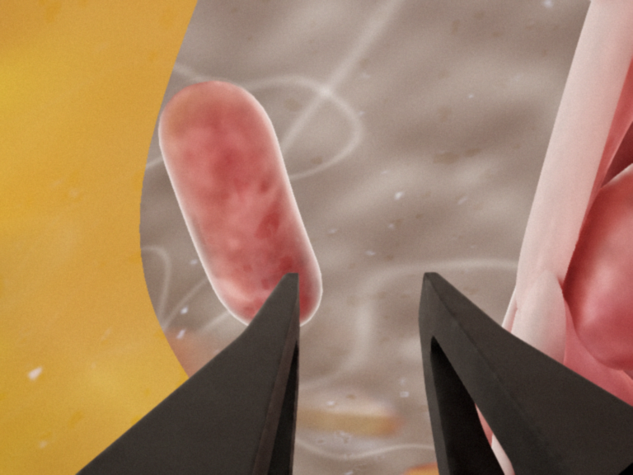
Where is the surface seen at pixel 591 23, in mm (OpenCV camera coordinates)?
(52, -40, 112)

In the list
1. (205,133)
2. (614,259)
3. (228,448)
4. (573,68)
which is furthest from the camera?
(205,133)

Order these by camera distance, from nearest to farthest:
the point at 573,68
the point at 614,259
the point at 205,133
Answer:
the point at 614,259 < the point at 573,68 < the point at 205,133

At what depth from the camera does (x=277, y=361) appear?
8.9 cm

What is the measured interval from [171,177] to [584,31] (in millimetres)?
111

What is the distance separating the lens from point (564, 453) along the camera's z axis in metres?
0.066

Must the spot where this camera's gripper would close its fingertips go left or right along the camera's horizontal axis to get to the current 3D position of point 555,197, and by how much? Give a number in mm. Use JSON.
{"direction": "right", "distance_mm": 37}

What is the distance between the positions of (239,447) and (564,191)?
77mm

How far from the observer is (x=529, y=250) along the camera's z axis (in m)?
0.131

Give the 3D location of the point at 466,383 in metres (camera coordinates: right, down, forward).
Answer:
(0.025, 0.024, 0.099)

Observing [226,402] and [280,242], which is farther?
[280,242]

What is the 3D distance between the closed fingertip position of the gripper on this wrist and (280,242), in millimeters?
45

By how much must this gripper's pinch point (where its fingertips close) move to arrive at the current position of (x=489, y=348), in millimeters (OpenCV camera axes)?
(17, 4, -44)

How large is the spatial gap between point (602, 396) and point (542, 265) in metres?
0.044

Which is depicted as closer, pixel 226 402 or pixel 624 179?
pixel 226 402

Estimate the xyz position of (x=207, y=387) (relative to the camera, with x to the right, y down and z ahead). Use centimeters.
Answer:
(-1.5, 2.0, 8.1)

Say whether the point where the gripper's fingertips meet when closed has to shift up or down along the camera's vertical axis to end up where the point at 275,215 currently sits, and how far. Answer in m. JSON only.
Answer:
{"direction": "up", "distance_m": 0.019}

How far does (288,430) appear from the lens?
116mm

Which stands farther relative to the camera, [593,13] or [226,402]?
[593,13]

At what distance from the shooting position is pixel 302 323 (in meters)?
0.193

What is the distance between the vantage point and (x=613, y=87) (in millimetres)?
93

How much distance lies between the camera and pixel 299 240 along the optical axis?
18.1 cm

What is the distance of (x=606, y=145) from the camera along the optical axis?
96 mm

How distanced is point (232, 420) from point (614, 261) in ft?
0.220

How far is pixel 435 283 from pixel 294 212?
0.066 meters

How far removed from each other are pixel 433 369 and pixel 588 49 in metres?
0.068

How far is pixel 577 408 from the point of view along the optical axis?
0.075 meters
